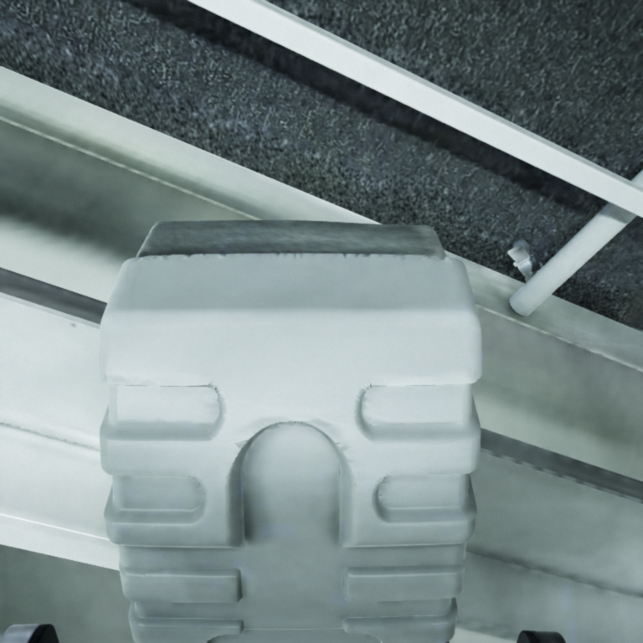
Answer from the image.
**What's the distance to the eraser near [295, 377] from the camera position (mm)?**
The depth is 77 millimeters.

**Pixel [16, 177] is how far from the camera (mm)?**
Around 649 millimeters.

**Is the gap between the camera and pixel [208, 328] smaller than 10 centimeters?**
Yes

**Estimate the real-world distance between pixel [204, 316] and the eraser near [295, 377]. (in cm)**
1.5 centimeters

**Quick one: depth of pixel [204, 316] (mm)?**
Somewhere near 78 millimeters.

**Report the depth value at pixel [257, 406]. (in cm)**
About 7.6 centimeters.

